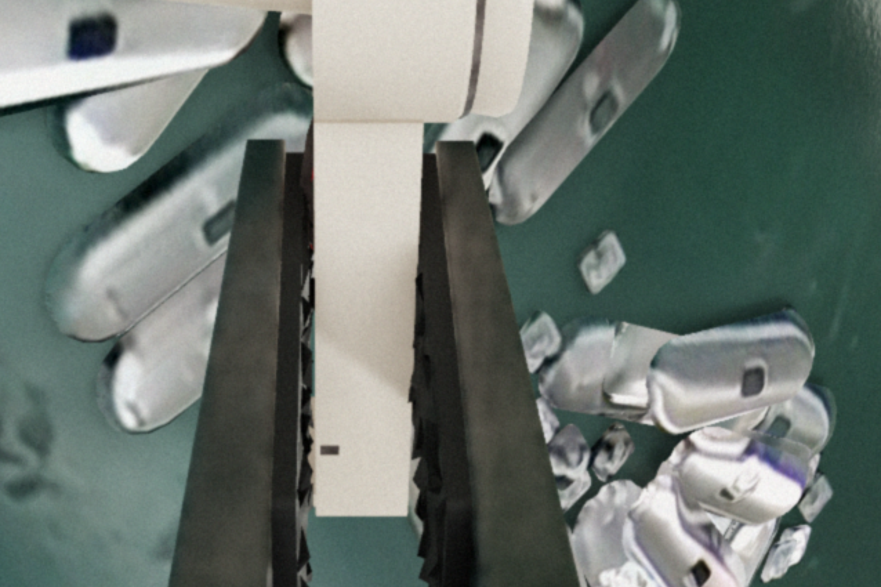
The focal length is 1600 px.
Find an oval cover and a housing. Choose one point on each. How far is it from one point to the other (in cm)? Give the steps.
Oval cover: pixel (586, 105), depth ≈ 28.4 cm
Housing: pixel (431, 15), depth ≈ 13.2 cm
Offset in the image plane ≈ 3.7 cm
Depth offset = 28.4 - 13.2 = 15.2 cm
Distance = √(offset in the image plane² + depth offset²) = √(3.7² + 15.2²) = 15.6 cm
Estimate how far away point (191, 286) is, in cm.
25.0
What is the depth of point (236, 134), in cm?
24.4
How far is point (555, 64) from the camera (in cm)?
27.9
